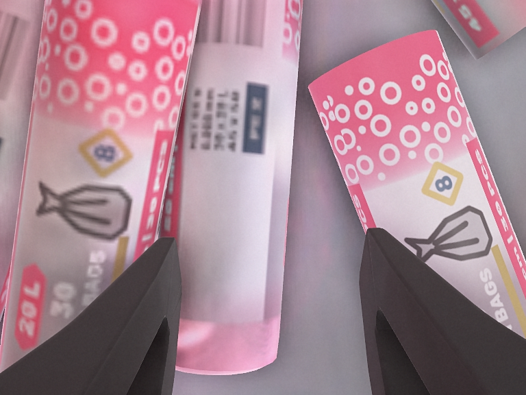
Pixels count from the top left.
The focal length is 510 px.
The fingertips would draw level with the spot at (87, 18) after a forward move of 18 mm.
In the gripper's forward direction, the gap from the tips to the spot at (181, 206) measures 11 mm.
The TCP must translate sideways to align with the spot at (181, 206), by 18 mm to the left.
